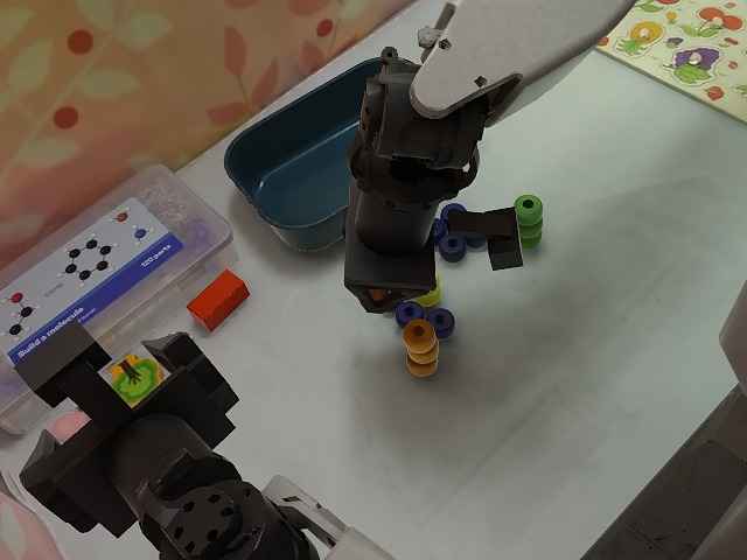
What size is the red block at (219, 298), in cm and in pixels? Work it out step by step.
True span ≈ 6.0 cm
Endpoints: (196, 321), (240, 279)
Apparent span = √((240 - 196)² + (321 - 279)²) = 61 px
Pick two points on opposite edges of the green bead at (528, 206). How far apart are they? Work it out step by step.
True span ≈ 2.9 cm
Endpoints: (528, 195), (528, 225)
Apparent span = 225 - 195 = 30 px
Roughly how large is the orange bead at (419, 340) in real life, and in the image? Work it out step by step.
True span ≈ 3.0 cm
Endpoints: (419, 319), (419, 353)
Apparent span = 353 - 319 = 34 px
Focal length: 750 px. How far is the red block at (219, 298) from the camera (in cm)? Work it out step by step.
Depth = focal length × true span / apparent span = 750 × 6.0 / 61 = 73.8 cm
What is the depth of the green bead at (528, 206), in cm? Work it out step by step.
Depth = focal length × true span / apparent span = 750 × 2.9 / 30 = 72.5 cm
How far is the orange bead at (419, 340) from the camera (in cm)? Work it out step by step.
Depth = focal length × true span / apparent span = 750 × 3.0 / 34 = 66.2 cm
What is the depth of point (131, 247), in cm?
75.9
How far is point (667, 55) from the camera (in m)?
0.87
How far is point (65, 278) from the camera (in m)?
0.75
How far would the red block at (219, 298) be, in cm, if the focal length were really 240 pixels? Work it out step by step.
Depth = focal length × true span / apparent span = 240 × 6.0 / 61 = 23.6 cm
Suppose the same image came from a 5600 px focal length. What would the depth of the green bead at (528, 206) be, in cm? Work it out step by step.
Depth = focal length × true span / apparent span = 5600 × 2.9 / 30 = 541.3 cm
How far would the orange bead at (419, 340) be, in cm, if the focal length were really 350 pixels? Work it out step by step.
Depth = focal length × true span / apparent span = 350 × 3.0 / 34 = 30.9 cm
